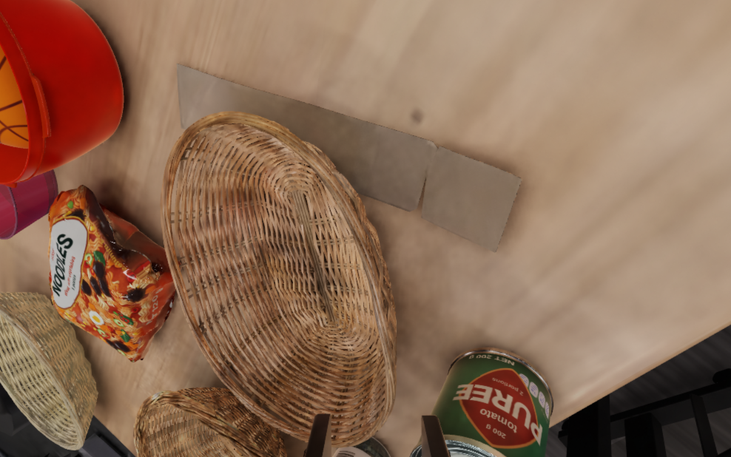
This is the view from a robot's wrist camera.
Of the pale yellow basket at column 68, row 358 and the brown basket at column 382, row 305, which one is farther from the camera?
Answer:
The pale yellow basket is farther.
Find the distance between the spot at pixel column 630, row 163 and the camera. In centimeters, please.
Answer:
19.9 centimeters or so.
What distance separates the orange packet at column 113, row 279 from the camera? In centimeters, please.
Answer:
It's about 35.2 centimeters away.
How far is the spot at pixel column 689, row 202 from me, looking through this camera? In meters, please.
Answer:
The spot at pixel column 689, row 202 sits about 0.194 meters away.
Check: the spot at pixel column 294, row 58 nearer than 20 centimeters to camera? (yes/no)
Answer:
No
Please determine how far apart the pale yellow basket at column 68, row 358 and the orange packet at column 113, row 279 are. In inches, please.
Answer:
Looks like 9.5 inches.
